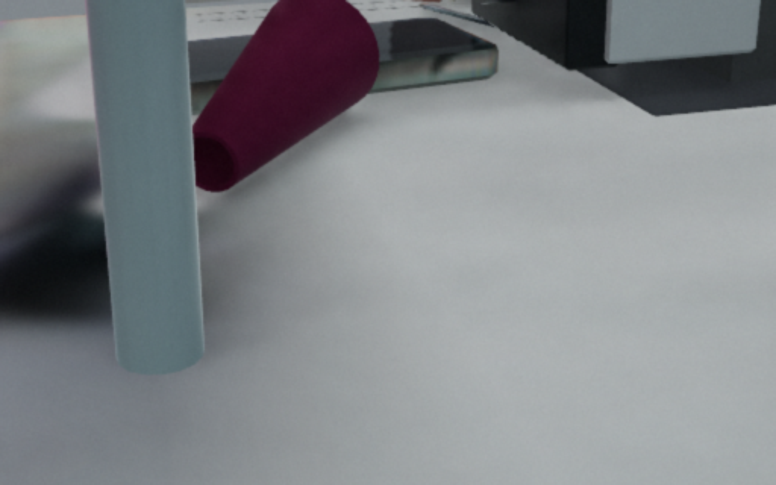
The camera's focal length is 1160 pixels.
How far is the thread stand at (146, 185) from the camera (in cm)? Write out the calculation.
Physical size ≈ 2.0 cm
Edges: (101, 188), (195, 183)
Size in pixels = sqrt((195 - 101)^2 + (188 - 183)^2) = 94 px
Distance from the camera = focal length * physical size / size in pixels = 1160 * 2.0 / 94 = 24.7 cm
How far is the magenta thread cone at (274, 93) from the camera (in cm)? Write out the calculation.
Physical size ≈ 3.9 cm
Edges: (244, 48), (304, 137)
Size in pixels = sqrt((304 - 244)^2 + (137 - 48)^2) = 107 px
Distance from the camera = focal length * physical size / size in pixels = 1160 * 3.9 / 107 = 42.3 cm
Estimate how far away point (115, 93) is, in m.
0.239
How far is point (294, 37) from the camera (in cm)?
41.4
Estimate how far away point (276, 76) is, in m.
0.395
